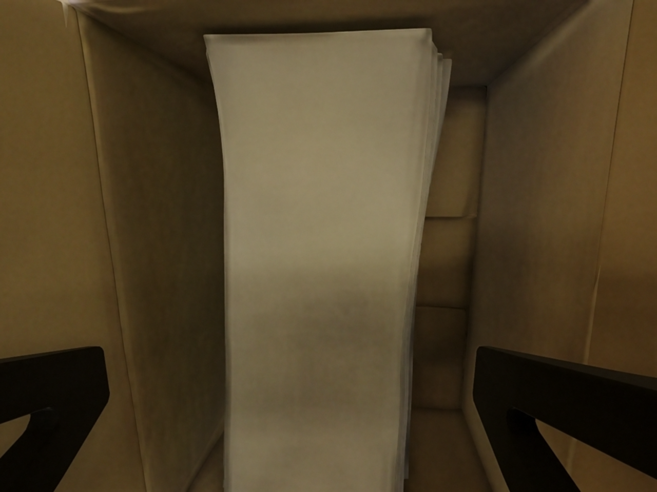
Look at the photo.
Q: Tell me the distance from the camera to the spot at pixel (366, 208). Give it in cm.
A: About 13.4 cm.
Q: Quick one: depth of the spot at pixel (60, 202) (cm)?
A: About 10.1 cm.
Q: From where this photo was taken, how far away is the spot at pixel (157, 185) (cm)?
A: About 14.0 cm.
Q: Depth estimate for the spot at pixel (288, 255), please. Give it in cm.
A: About 14.0 cm.
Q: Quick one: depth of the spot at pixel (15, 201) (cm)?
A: About 9.3 cm.
